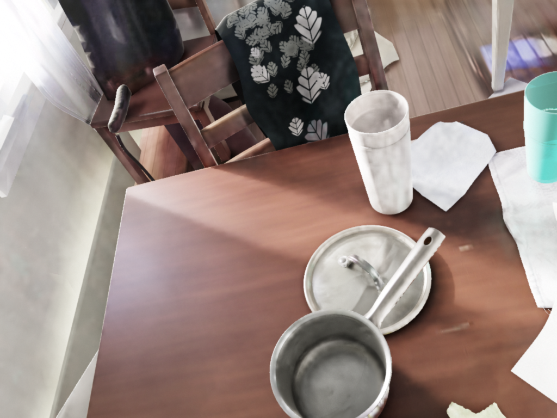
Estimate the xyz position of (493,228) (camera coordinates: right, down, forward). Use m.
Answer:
(0.327, 0.030, 0.777)

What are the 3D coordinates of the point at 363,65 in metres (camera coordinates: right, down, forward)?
(0.171, -0.291, 1.033)

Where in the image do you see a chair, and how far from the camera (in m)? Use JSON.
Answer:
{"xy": [127, 106], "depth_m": 1.704}

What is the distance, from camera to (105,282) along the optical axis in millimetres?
1859

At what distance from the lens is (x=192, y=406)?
0.739 metres

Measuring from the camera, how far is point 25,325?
1.455 metres

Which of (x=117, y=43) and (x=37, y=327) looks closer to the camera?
(x=37, y=327)

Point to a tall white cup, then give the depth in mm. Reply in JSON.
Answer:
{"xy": [393, 185], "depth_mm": 780}

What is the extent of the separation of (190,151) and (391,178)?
4.578ft

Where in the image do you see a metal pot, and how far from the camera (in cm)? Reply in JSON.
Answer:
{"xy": [343, 350], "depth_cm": 72.3}

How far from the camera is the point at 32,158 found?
1625mm

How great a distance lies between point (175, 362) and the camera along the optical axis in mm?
790

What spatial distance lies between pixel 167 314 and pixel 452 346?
1.474 ft

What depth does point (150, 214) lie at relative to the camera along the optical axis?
1003mm

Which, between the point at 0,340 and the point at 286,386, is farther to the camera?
the point at 0,340

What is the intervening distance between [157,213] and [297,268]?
33.0 centimetres

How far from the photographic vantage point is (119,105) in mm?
1683

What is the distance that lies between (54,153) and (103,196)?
0.295 meters

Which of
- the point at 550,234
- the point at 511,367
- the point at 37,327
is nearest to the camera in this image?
the point at 511,367

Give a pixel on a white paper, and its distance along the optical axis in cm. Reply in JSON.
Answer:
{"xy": [436, 178], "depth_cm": 85.3}

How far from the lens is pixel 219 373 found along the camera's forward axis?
758 millimetres
